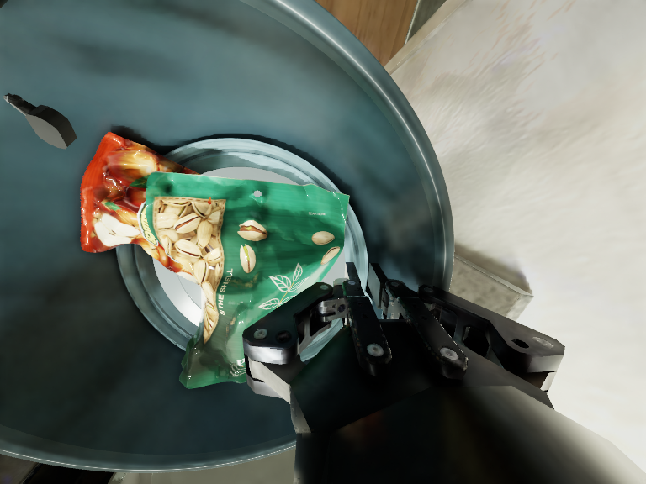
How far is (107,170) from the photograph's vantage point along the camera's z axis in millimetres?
131

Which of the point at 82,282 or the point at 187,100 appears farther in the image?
the point at 82,282

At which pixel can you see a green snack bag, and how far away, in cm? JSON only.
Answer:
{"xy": [304, 234], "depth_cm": 15.0}

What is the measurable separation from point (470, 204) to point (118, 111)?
355 mm

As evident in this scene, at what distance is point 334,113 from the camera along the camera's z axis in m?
0.105

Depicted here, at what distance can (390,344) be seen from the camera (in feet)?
0.256

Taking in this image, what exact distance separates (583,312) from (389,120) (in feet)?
0.721

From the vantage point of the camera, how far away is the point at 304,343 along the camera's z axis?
10.3 centimetres

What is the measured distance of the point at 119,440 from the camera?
143 mm

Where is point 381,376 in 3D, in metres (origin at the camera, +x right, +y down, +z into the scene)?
(0.020, 0.045, 0.064)

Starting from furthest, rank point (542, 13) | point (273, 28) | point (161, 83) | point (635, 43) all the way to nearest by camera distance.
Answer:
point (542, 13)
point (635, 43)
point (161, 83)
point (273, 28)

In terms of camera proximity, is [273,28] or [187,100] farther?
[187,100]

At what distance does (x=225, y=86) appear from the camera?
4.31 inches

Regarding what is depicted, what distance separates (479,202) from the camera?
247 millimetres

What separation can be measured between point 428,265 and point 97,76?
0.209 m

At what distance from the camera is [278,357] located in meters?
0.073

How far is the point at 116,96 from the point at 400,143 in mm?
156

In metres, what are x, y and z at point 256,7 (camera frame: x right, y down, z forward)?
(-0.023, -0.081, 0.065)
